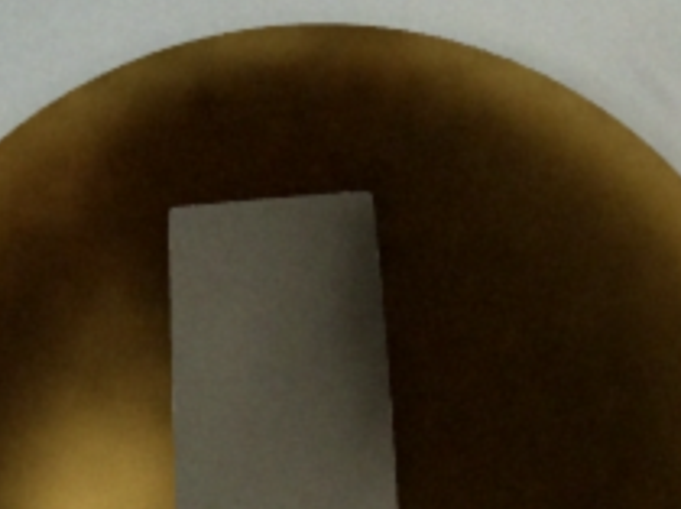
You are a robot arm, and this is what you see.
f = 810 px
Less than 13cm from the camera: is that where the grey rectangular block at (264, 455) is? no
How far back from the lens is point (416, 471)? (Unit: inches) 8.4in
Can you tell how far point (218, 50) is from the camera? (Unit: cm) 29.2cm
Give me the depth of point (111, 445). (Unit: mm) 212mm
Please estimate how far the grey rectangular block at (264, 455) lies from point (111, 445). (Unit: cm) 5.5cm
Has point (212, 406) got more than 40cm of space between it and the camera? no
